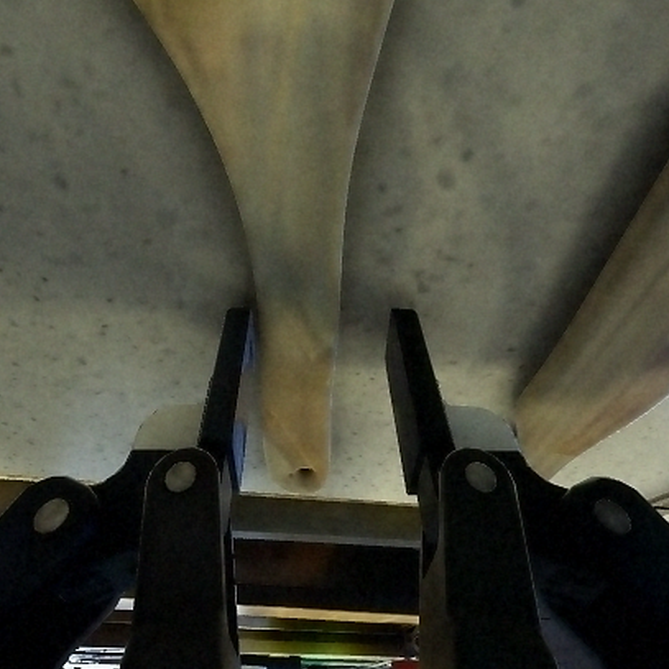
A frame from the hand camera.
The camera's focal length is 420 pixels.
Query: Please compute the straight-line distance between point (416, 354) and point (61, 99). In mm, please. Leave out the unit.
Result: 86
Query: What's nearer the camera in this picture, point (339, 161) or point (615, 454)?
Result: point (339, 161)
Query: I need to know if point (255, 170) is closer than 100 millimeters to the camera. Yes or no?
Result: Yes
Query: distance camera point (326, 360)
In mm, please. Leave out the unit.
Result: 120
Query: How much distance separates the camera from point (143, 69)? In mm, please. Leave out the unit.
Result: 61
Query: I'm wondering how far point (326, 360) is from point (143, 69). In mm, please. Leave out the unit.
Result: 82
